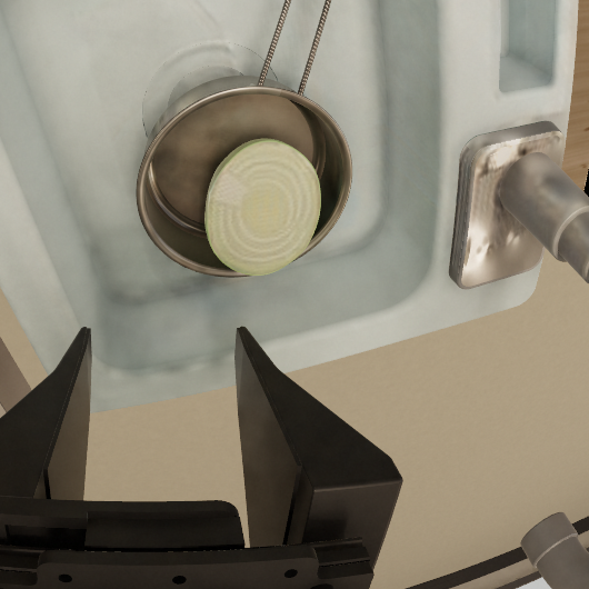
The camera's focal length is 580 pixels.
Of pixel (567, 560) and the metallic container at (159, 190), nearest the camera position is pixel (567, 560).
The estimated depth of pixel (482, 280) from the camera is 285 millimetres.
Depth comparison of the green toy vegetable at (265, 191) and pixel (172, 557): the farther is the green toy vegetable at (265, 191).
Between pixel (71, 226) and pixel (166, 289), the lens is nearest to pixel (71, 226).
In this image, the depth of pixel (295, 3) is roughly 233 millimetres.
The z-distance from the camera to pixel (271, 382) is 153 millimetres.
